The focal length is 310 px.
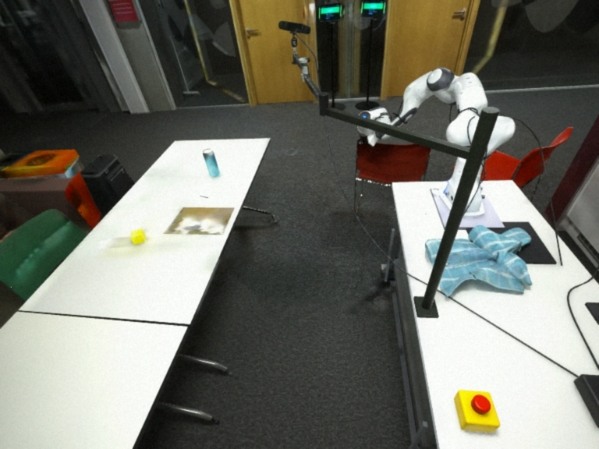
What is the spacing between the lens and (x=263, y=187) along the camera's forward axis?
3.084m

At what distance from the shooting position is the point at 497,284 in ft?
3.491

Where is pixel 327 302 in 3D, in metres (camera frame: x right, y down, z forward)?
(0.186, 0.508, 2.001)

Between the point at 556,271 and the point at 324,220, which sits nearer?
the point at 556,271

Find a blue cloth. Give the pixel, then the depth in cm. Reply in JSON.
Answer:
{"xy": [487, 256], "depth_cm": 115.3}

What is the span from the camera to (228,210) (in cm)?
162.4

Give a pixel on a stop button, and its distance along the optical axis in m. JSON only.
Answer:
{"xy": [470, 413], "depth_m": 0.770}

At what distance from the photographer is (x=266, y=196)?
2957 millimetres

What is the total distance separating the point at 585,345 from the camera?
926 millimetres

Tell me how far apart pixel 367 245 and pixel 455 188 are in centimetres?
102.9

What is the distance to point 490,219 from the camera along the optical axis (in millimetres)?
1347

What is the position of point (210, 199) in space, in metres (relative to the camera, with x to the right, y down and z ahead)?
(-0.498, -0.142, 1.720)

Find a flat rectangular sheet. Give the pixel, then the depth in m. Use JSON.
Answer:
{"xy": [205, 222], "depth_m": 1.562}

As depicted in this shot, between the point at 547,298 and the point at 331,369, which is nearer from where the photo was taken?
the point at 547,298

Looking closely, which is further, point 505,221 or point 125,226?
point 125,226

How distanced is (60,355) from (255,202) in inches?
78.50

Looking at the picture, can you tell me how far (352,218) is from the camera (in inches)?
102.30

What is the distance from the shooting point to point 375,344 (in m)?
1.759

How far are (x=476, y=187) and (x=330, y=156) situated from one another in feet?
7.220

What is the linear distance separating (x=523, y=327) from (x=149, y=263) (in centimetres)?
146.6
